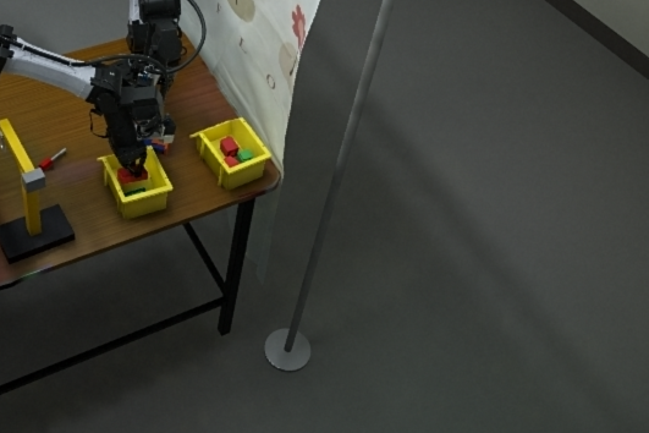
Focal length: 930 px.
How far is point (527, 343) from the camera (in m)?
2.866
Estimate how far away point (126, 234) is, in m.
2.056
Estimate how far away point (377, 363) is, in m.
2.757
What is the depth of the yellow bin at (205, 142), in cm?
232.5
